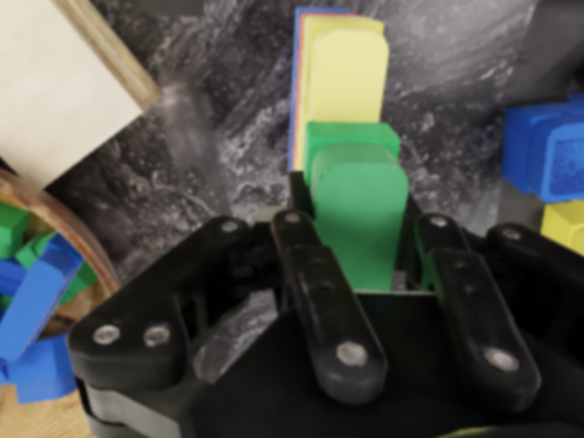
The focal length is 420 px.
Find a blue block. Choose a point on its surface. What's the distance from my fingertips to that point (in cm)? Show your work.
Where the fingertips would meet: at (341, 193), depth ≈ 17.1 cm
Blue block: at (573, 165), depth ≈ 30.0 cm
Ahead = object depth − fingertip depth = 30.0 − 17.1 = 12.9 cm
Right of the fingertips ≈ 19.1 cm
Down from the fingertips ≈ -2.1 cm
Distance = √(ahead² + right² + down²) = √(12.9² + 19.1² + (-2.1)²) = 23.1 cm
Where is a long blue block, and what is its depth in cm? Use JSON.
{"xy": [10, 340], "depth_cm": 37.1}
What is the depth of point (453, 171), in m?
0.368
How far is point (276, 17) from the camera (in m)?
0.317
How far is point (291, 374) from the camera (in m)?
0.077
